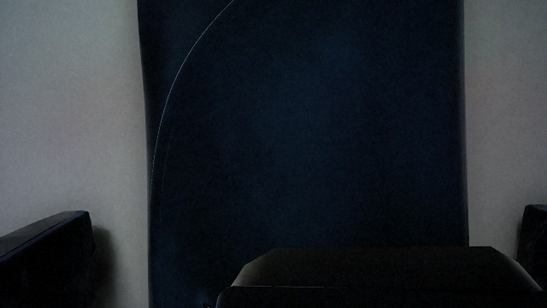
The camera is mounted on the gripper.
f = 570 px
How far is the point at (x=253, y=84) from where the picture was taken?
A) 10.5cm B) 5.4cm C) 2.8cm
A) 10.5cm

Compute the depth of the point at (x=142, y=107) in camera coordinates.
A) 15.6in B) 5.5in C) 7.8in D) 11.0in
B) 5.5in

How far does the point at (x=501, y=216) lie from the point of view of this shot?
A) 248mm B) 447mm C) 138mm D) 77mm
C) 138mm

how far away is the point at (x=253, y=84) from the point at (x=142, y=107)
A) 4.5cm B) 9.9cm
A) 4.5cm

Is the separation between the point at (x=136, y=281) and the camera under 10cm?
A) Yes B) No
B) No

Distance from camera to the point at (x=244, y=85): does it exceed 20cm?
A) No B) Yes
A) No

